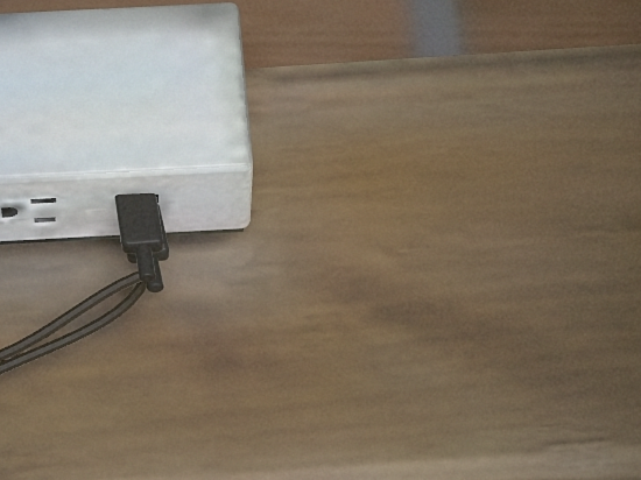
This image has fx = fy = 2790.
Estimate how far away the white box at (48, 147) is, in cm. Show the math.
Physical size ≈ 8.2 cm
Endpoints: (42, 11), (53, 242)
Size in the image = √((53 − 42)² + (242 − 11)²) = 231 px
Distance from the camera = focal length × physical size / size in the image = 2790 × 8.2 / 231 = 99.0 cm
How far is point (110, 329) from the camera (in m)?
0.983
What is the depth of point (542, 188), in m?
1.015
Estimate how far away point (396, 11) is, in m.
1.122
